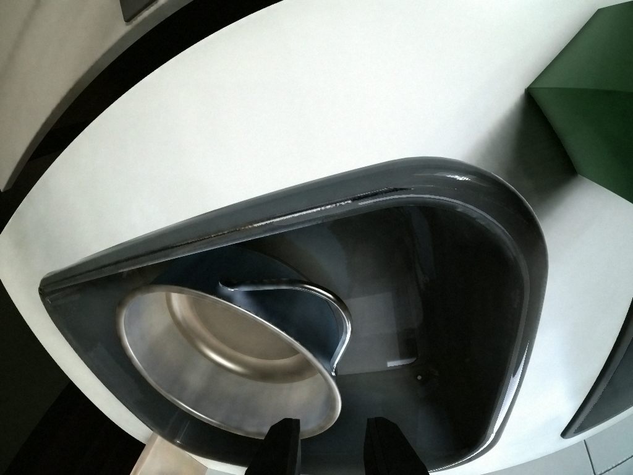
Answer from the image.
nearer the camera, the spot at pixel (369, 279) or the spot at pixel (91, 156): The spot at pixel (91, 156).
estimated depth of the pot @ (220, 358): 186 millimetres.
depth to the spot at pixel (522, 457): 120 millimetres.
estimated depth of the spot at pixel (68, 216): 82 millimetres.
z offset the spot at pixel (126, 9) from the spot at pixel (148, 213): 64 millimetres.
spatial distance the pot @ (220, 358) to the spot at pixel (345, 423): 100 millimetres.
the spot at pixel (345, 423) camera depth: 161 millimetres.
